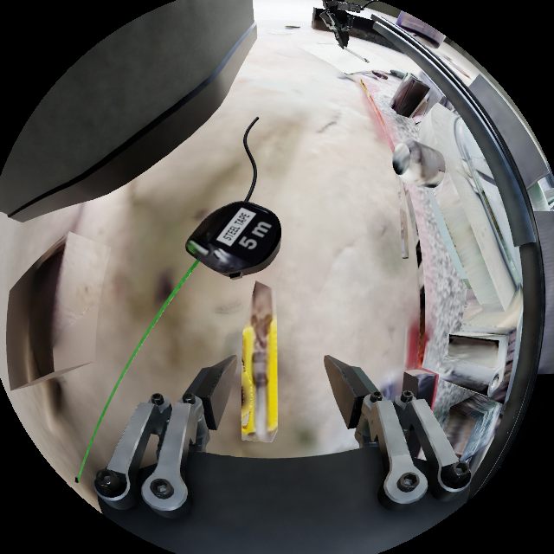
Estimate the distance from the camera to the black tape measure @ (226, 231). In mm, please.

167 mm

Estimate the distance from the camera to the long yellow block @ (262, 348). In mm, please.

179 mm

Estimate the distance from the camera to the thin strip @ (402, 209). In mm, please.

200 mm

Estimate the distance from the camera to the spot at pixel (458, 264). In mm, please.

182 mm

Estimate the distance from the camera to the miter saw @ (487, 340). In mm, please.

117 mm

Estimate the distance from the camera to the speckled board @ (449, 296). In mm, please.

185 mm

